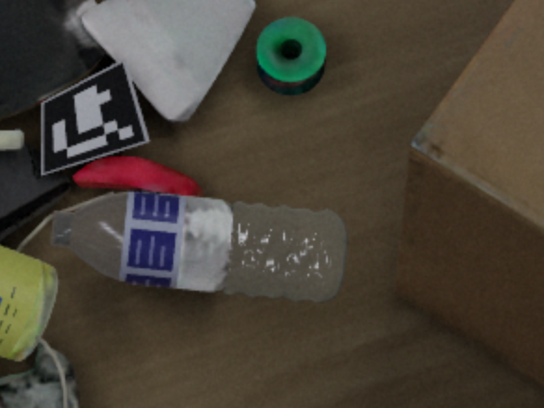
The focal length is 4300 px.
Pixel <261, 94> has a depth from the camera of 2.75 meters.
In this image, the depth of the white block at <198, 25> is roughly 2.75 meters.
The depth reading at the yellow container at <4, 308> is 2.62 meters.
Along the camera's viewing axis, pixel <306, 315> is 2.70 meters out.
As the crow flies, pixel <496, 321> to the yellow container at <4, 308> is 0.30 meters.
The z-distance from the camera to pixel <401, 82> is 2.76 meters.
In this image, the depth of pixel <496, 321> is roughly 2.63 meters.
